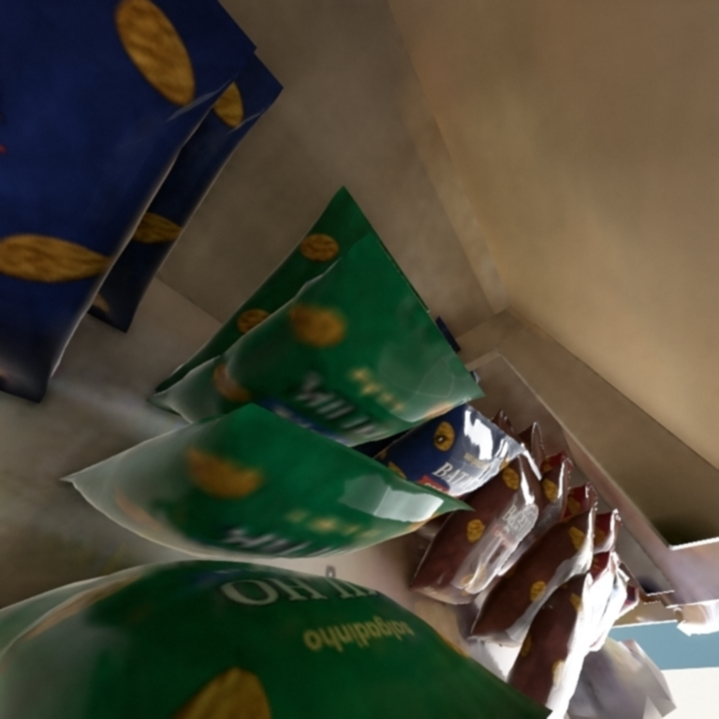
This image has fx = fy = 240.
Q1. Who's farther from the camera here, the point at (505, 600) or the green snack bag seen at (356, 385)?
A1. The point at (505, 600).

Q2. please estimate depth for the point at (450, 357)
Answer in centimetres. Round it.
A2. ~15 cm.

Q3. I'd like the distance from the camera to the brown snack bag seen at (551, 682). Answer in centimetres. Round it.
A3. ~33 cm.

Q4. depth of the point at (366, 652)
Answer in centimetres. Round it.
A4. ~8 cm.

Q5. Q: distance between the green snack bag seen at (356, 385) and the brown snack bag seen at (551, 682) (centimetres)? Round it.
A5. ~55 cm.

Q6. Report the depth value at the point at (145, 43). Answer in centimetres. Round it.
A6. ~10 cm.

